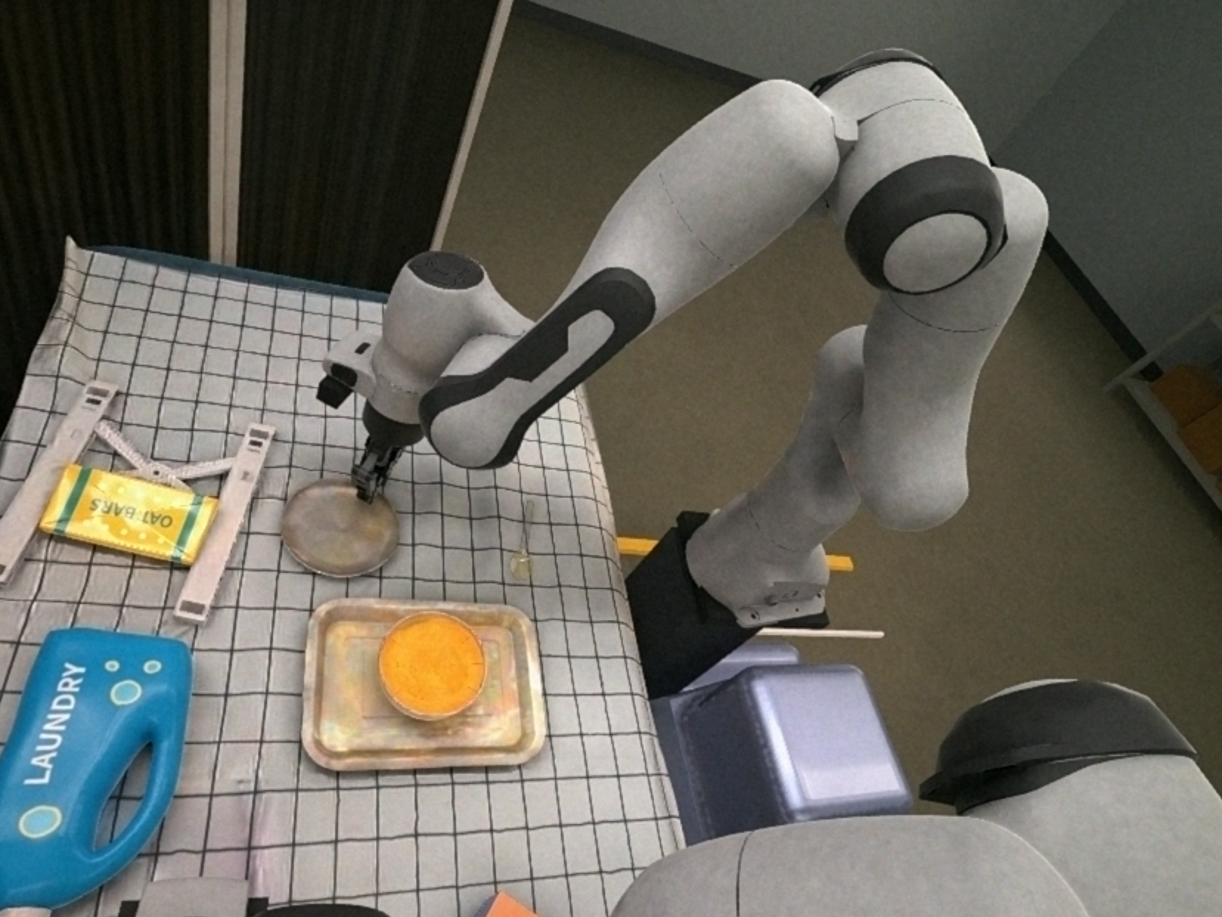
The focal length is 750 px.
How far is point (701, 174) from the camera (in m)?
0.551
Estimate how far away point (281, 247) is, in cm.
142.9
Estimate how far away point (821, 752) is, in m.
0.938
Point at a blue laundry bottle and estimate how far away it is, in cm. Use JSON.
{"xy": [59, 740], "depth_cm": 63.4}
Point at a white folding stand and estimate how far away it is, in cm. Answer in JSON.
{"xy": [225, 527], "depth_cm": 84.0}
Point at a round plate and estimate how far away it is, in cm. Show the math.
Location: (350, 521)
Endpoints: (280, 527), (399, 527)
Size in pixels = 399 − 280 = 119 px
Physical size ≈ 13.8 cm
Distance from the camera = focal length × physical size ÷ size in pixels = 750 × 13.8 ÷ 119 = 87.0 cm
